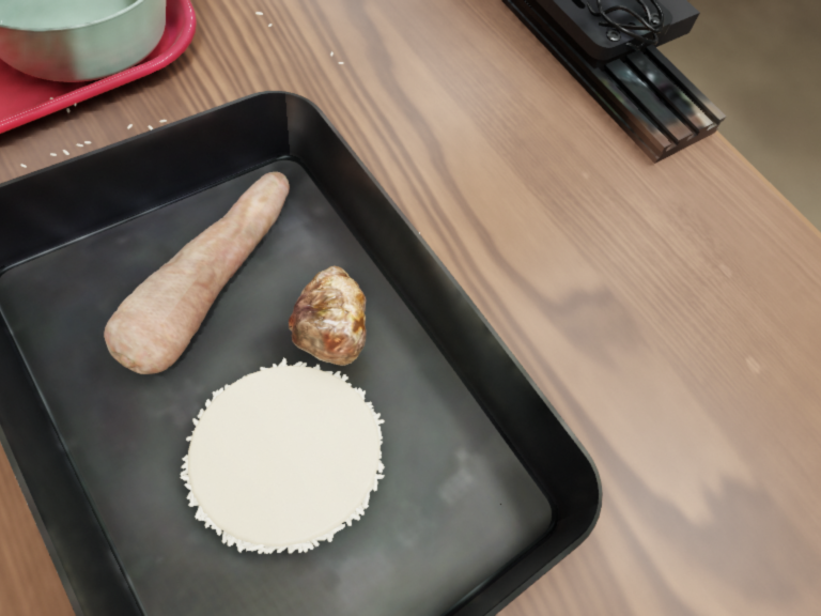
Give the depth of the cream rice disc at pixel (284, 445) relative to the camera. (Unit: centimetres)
About 29.8 centimeters.
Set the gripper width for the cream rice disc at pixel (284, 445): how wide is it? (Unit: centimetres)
About 8.8 centimeters.
